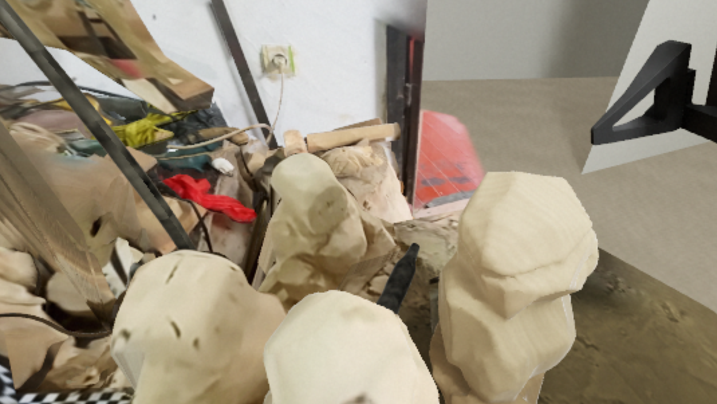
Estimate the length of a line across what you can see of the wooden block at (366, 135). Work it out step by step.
Actual size ≈ 22.1 cm
Edges: (308, 142), (400, 131)
Size in the image = √((400 - 308)² + (142 - 131)²) = 93 px
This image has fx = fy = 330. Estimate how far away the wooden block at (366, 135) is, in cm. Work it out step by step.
Distance from the camera = focal length × actual size / size in the image = 330 × 22.1 / 93 = 78.4 cm
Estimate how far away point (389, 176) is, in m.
0.78
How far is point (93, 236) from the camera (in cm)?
42.8
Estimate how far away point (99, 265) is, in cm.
42.4
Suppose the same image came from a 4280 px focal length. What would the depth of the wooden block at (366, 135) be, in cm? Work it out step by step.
Distance from the camera = focal length × actual size / size in the image = 4280 × 22.1 / 93 = 1017.1 cm
